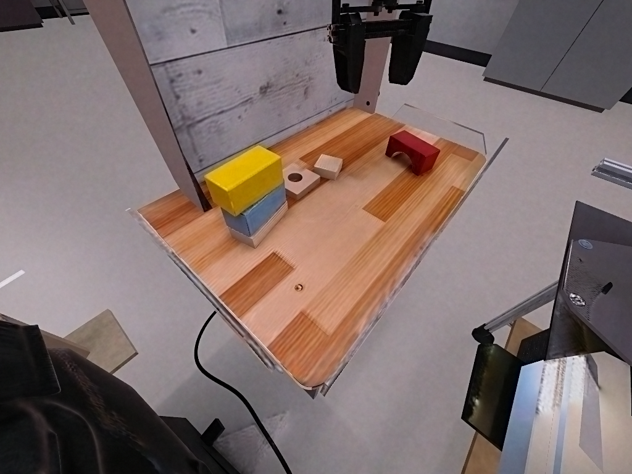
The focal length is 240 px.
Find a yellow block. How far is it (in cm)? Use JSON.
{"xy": [263, 168], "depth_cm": 19.8}
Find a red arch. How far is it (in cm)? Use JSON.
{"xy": [419, 147], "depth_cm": 30.9}
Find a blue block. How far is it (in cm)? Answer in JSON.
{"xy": [265, 203], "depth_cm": 22.4}
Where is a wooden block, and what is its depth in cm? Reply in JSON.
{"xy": [292, 171], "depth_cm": 30.0}
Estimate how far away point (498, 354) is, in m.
0.18
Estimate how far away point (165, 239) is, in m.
0.24
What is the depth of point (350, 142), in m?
0.37
